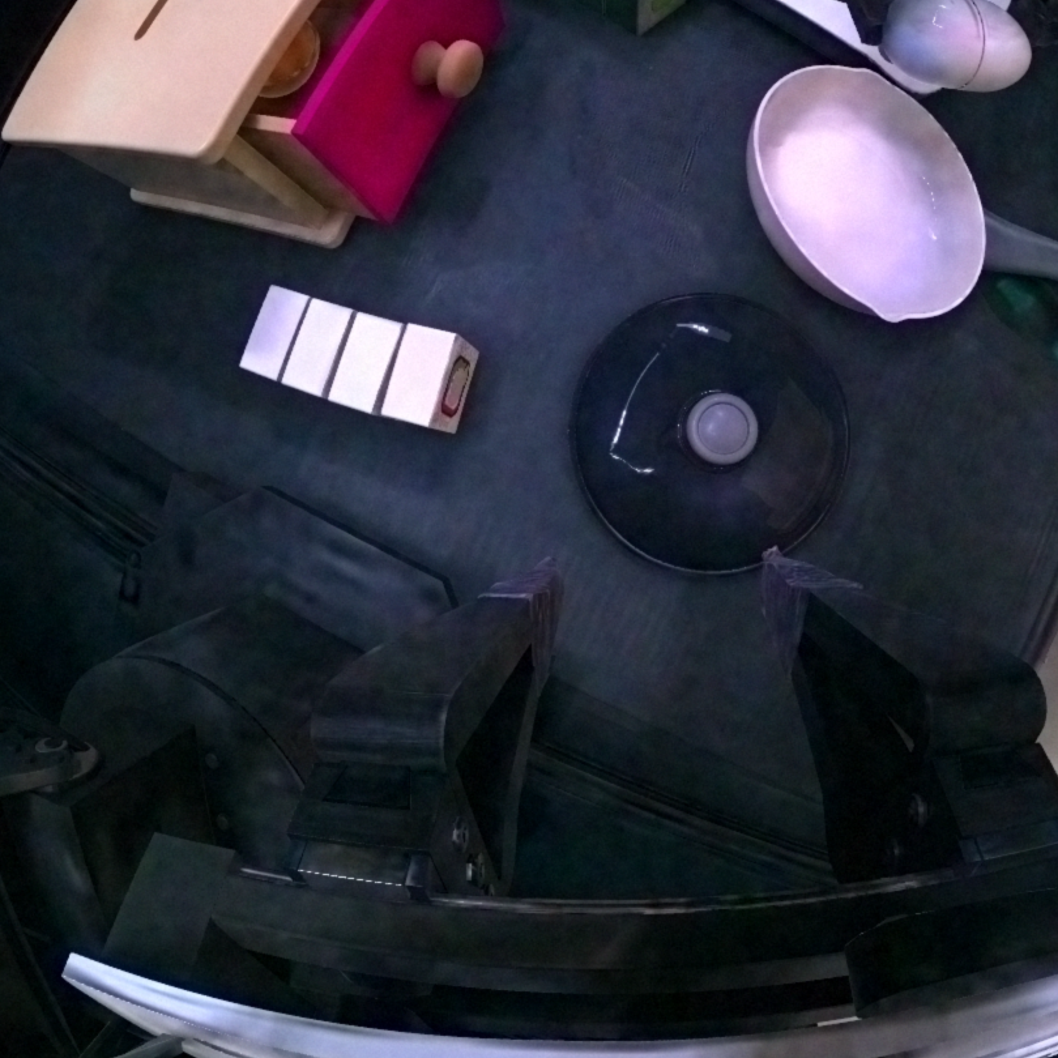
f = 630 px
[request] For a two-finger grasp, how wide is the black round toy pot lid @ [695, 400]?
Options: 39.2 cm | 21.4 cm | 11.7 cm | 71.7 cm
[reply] 11.7 cm
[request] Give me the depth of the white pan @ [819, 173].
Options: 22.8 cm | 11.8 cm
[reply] 22.8 cm
